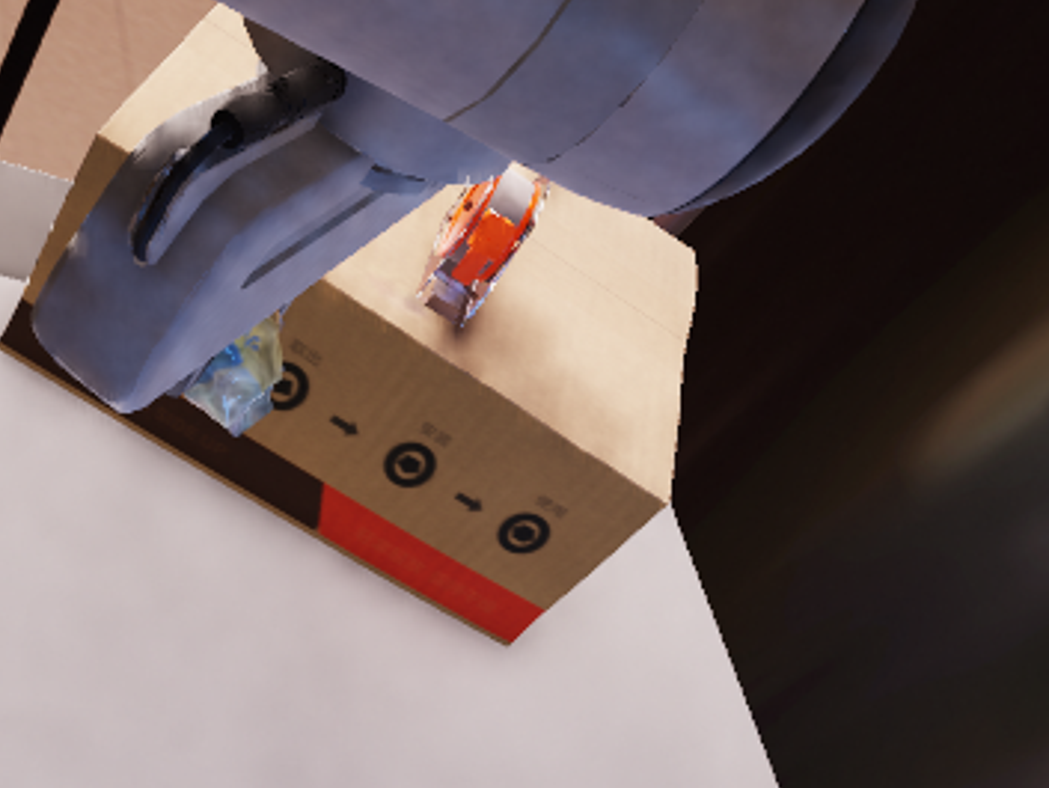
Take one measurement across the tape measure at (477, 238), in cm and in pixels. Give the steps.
Real size: about 7.0 cm
Edges: (428, 308), (522, 175)
Size in the image = sqrt((522 - 428)^2 + (308 - 175)^2) = 163 px
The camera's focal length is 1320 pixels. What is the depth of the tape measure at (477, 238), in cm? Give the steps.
Depth = focal length * real size / size in the image = 1320 * 7.0 / 163 = 56.7 cm
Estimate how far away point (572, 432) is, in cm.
56.4
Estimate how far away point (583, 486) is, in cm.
57.5
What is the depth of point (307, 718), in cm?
55.5
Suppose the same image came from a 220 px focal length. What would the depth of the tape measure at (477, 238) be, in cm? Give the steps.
Depth = focal length * real size / size in the image = 220 * 7.0 / 163 = 9.4 cm
